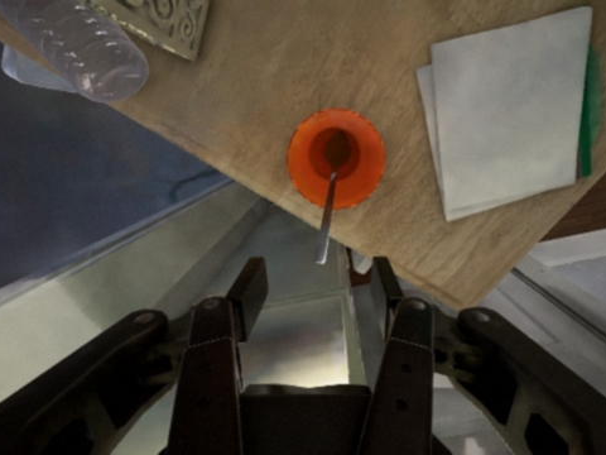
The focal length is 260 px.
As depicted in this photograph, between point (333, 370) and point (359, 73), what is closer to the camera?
point (359, 73)

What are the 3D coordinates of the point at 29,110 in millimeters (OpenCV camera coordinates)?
(-1105, -482, 1201)

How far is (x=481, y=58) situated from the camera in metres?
0.229

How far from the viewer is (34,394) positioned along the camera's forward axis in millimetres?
64

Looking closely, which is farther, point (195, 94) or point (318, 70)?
point (195, 94)

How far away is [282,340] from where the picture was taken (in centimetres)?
35.9

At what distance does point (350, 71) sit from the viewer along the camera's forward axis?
250mm

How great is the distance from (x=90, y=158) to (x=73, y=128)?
0.127m

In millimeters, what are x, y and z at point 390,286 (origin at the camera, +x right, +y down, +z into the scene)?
(35, 23, 97)

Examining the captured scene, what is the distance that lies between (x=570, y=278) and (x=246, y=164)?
4.556ft

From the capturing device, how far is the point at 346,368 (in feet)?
0.942

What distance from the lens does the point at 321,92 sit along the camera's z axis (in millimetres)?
259

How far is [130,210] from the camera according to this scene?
51.98 inches

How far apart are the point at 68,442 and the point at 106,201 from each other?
1.508m

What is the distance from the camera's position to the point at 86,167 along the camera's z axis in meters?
1.265

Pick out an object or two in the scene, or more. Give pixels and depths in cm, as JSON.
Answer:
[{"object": "white patterned napkin holder", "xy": [173, 17], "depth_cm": 21.4}, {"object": "spoon", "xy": [338, 154], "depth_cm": 25.5}, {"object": "white folded sheets", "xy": [520, 127], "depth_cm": 24.4}]

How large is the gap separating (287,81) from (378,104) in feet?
0.309

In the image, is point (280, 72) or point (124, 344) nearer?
point (124, 344)
